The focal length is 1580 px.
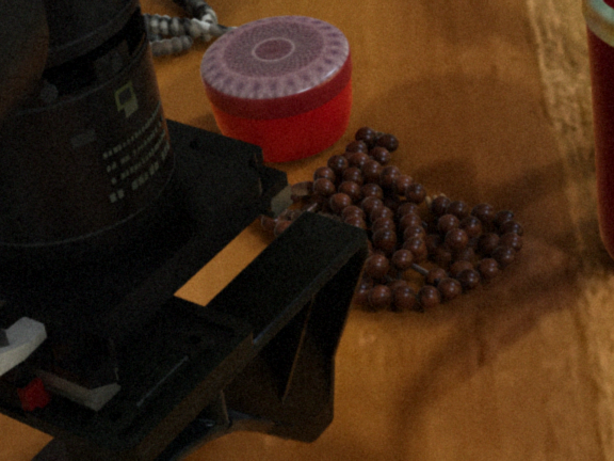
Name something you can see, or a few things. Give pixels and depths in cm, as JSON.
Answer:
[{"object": "small red round tin", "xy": [305, 129], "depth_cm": 65.4}, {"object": "brown bead rosary", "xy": [369, 180], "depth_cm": 63.4}]

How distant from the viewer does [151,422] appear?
14.24 inches

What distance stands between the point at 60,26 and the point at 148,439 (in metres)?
0.095

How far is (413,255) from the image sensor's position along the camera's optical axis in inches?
23.29

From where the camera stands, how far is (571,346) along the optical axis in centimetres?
55.9

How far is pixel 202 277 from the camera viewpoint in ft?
2.026

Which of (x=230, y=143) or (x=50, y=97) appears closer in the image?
(x=50, y=97)

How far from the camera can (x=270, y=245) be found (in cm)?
41.9

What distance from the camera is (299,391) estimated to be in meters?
0.450

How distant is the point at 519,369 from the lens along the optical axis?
0.554 m

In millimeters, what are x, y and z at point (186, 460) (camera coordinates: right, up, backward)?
(-42, -79, -542)

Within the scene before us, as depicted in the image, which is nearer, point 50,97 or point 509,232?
point 50,97

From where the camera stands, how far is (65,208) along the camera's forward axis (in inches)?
14.55

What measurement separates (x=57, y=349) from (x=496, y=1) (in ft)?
1.423

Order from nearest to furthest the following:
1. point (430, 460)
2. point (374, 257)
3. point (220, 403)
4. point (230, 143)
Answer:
point (220, 403) → point (230, 143) → point (430, 460) → point (374, 257)

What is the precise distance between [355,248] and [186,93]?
0.319 metres

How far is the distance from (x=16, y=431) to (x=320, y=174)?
0.529ft

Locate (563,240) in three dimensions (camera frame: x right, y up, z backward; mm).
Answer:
(99, -4, -604)
